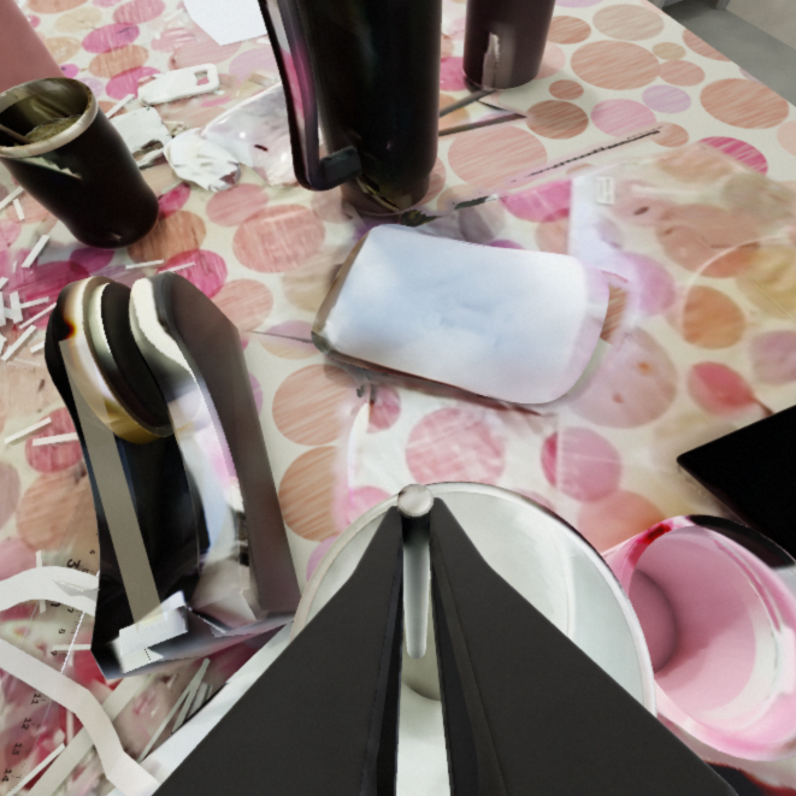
| deeper object, the black tape dispenser vs the black vacuum flask | black vacuum flask |
| longest extent of the black tape dispenser (centimeters) | 18.3 |
